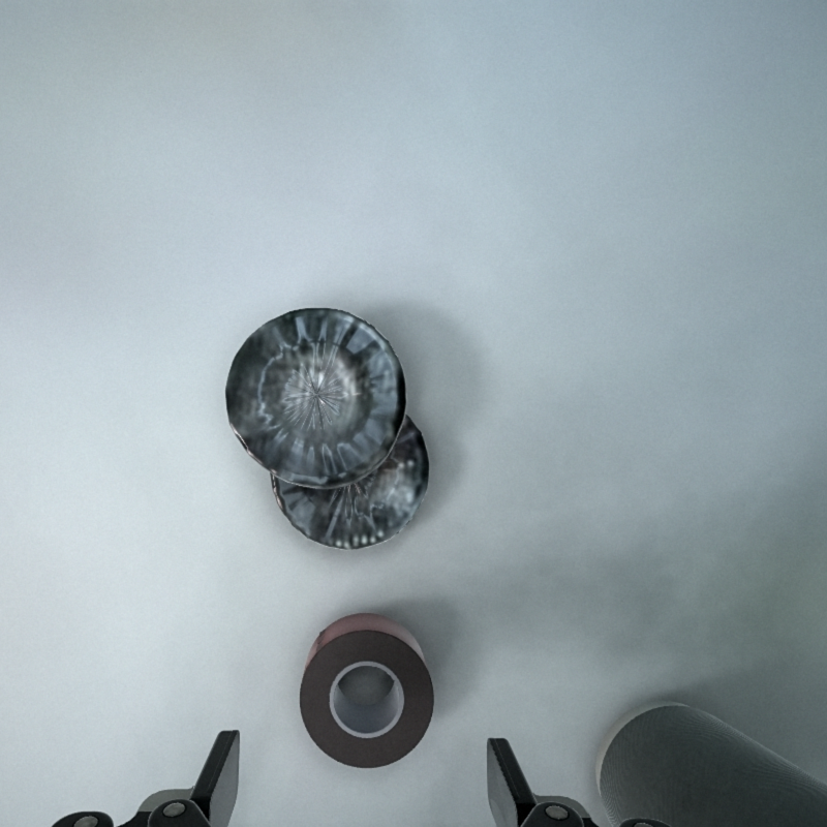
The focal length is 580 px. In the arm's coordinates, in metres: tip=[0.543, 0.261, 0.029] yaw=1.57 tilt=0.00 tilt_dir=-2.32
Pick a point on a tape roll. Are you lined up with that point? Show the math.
Tape roll: pixel (353, 738)
Where the gripper would land: (360, 676)
Gap right in the picture ≈ -0.003 m
Gap up in the picture ≈ -0.013 m
Picture right, in the arm's axes = (cos(yaw), sin(yaw)) = (cos(1.57), sin(1.57)) = (0.001, 1.000)
Picture up, in the arm's axes = (-sin(yaw), cos(yaw)) = (-1.000, 0.001)
Move = gap right × picture right + gap up × picture up = -0.003 × (0.001, 1.000) + (-0.013) × (-1.000, 0.001) = (0.013, -0.003) m
New position = tip + move = (0.543, 0.261) + (0.013, -0.003) = (0.556, 0.258) m
Length of the move = √(0.013² + (-0.003)²) = 0.013 m
Lined up (within 0.02 m)? 0.013 < 0.02, so yes
